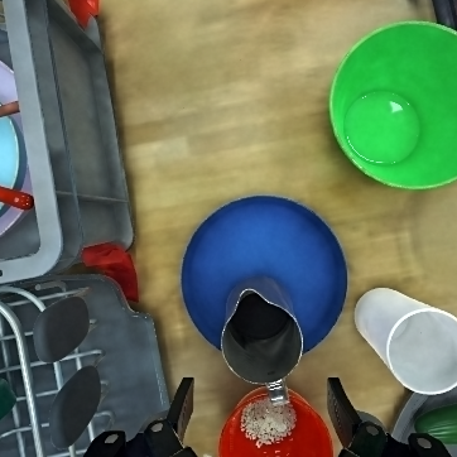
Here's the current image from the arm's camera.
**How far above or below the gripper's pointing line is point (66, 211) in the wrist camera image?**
Approximately 11.8 cm up.

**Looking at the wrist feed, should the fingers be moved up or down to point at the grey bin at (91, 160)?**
Camera frame says up.

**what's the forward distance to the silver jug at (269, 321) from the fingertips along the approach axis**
12.0 cm or so.

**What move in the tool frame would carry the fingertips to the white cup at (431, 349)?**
Measured from the fingertips in the tool frame, the white cup at (431, 349) lies 17.1 cm to the right, 1.5 cm down and 7.6 cm forward.

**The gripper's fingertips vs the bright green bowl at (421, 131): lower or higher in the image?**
The gripper's fingertips are lower in the image.

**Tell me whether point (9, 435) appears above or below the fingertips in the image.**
In the image, point (9, 435) is below the fingertips.

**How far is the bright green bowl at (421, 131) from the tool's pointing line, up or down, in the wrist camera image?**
Just 21.5 cm up.

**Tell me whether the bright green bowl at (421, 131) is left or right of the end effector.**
Right, I think.

